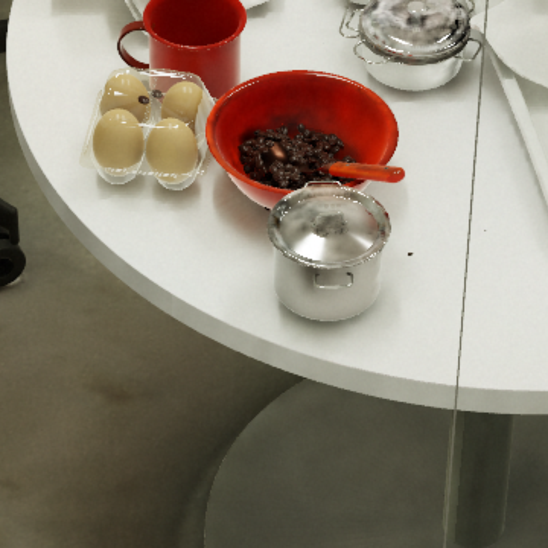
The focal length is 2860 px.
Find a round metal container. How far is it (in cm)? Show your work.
Location: (426, 73)
Endpoints: (377, 80), (477, 54)
Size in the image = √((477 - 377)² + (80 - 54)²) = 103 px
True size ≈ 9.2 cm
Depth = focal length × true size / size in the image = 2860 × 9.2 / 103 = 255.5 cm
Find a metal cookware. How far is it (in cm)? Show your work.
Location: (334, 236)
Endpoints: (268, 226), (390, 226)
Size in the image = 390 - 268 = 122 px
True size ≈ 9.9 cm
Depth = focal length × true size / size in the image = 2860 × 9.9 / 122 = 232.1 cm
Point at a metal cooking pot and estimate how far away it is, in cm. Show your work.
Location: (361, 283)
Endpoints: (274, 277), (380, 288)
Size in the image = √((380 - 274)² + (288 - 277)²) = 107 px
True size ≈ 8.7 cm
Depth = focal length × true size / size in the image = 2860 × 8.7 / 107 = 232.5 cm
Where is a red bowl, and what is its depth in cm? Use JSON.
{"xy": [318, 95], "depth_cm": 248.7}
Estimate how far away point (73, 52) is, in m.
2.582
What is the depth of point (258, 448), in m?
3.195
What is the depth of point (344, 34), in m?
2.613
